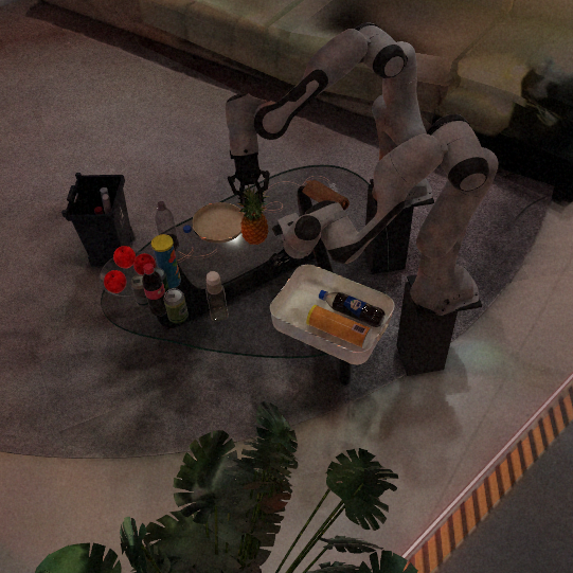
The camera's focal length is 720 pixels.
Work out how far the beige plate @ (x=217, y=216) is from the camera's viewpoint. Round it. 2.7 metres
In this picture, how far from the camera is the cola bottle @ (x=154, y=289)? Round it. 2.3 metres
Need depth of the black trash bin @ (x=87, y=207) from the camera. Round it. 3.0 metres
What's the distance to the orange chips can @ (x=335, y=321) from the camera position? Round it. 2.3 metres
Which object, the pineapple @ (x=256, y=236) or the spot at (x=502, y=282), has more distance to the camera? the spot at (x=502, y=282)
